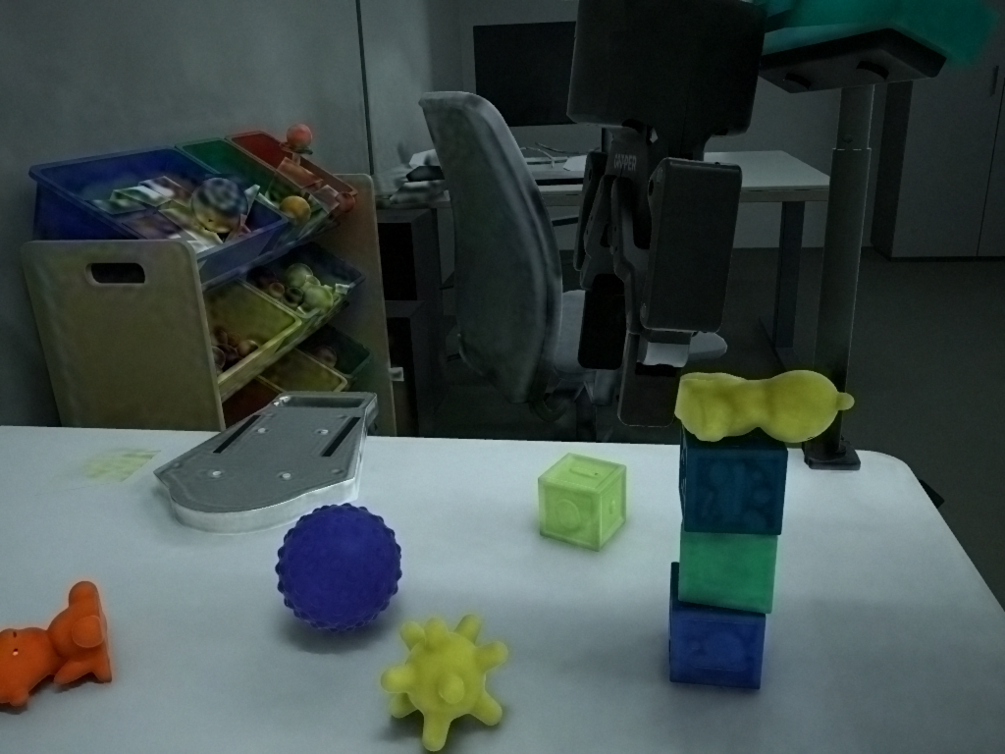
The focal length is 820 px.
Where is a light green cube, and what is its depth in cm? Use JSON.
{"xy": [576, 492], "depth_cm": 63.7}
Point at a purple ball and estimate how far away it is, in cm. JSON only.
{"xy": [336, 548], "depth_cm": 52.8}
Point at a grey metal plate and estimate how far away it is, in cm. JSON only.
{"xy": [277, 469], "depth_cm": 76.0}
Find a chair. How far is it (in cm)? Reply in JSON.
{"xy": [485, 196], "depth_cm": 191.2}
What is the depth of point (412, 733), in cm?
47.5
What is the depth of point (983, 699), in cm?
48.2
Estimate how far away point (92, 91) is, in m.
1.640
